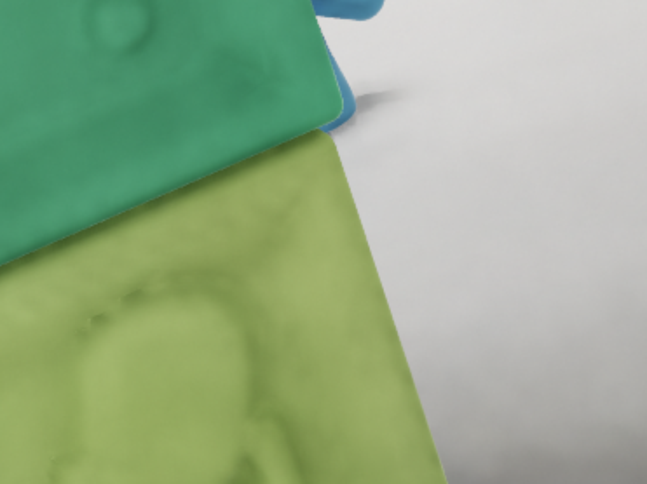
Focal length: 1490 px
As the crow flies, the surface at (x=313, y=119) to the surface at (x=220, y=251) is 0.6 inches.
As the crow flies, the surface at (x=21, y=13) to the surface at (x=442, y=114) is 12.4 inches.
As the crow flies, the surface at (x=6, y=265) to the surface at (x=483, y=470) is 6.2 inches.
The distance between the lens and the surface at (x=220, y=251) is 5.6 inches.
The surface at (x=21, y=13) has a depth from the camera of 5.1 inches.
The depth of the surface at (x=483, y=470) is 10.9 inches.
